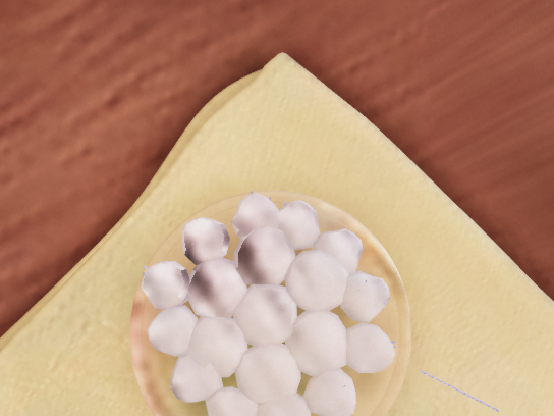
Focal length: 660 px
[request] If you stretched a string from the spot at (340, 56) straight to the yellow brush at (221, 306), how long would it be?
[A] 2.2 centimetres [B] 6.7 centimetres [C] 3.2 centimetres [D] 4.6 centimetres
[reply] [B] 6.7 centimetres
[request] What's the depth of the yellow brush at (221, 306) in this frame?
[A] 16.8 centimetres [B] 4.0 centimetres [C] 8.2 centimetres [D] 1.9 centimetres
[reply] [C] 8.2 centimetres
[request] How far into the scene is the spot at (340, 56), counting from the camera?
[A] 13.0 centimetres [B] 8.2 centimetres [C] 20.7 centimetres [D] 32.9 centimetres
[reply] [A] 13.0 centimetres
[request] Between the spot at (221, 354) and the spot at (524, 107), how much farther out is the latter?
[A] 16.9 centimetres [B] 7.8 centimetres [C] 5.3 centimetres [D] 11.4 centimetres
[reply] [C] 5.3 centimetres
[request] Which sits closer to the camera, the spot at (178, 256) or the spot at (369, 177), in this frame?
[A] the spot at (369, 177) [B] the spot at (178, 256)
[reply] [B] the spot at (178, 256)
